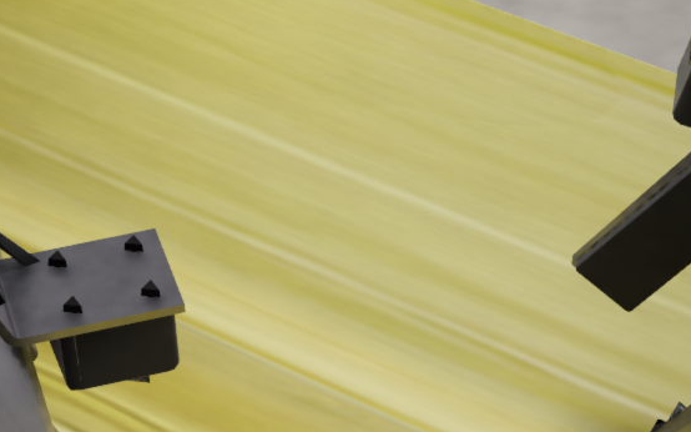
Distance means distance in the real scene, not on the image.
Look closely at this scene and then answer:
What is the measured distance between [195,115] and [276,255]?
7.8 cm

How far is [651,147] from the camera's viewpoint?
2.641ft

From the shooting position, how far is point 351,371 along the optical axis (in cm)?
71.2

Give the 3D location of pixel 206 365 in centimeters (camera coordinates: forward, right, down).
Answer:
(71.3, -3.8, 4.1)

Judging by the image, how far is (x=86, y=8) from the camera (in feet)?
2.842

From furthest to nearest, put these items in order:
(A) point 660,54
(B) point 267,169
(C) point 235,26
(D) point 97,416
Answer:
(A) point 660,54 > (C) point 235,26 > (B) point 267,169 > (D) point 97,416

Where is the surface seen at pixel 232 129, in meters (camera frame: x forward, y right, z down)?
(0.809, -0.035, -0.027)

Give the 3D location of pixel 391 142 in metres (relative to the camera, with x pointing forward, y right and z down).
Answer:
(0.804, 0.014, -0.022)

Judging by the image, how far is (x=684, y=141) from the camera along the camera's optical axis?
2.652 feet

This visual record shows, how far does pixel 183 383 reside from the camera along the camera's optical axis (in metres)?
0.706

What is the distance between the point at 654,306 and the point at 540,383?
0.049 meters

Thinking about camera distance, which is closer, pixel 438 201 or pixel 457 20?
pixel 438 201

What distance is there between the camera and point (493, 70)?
0.840 m

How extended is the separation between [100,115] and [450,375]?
0.537 feet

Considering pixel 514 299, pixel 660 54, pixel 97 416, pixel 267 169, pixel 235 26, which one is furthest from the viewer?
pixel 660 54

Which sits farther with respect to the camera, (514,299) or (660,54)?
(660,54)

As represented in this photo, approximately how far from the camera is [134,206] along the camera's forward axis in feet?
2.538

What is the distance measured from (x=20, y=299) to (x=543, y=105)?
324 mm

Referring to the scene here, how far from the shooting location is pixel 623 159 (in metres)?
0.800

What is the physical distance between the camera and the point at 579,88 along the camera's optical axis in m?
0.832

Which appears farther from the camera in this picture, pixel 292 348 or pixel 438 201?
pixel 438 201

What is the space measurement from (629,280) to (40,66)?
0.249 metres

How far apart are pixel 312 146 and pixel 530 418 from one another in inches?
5.57
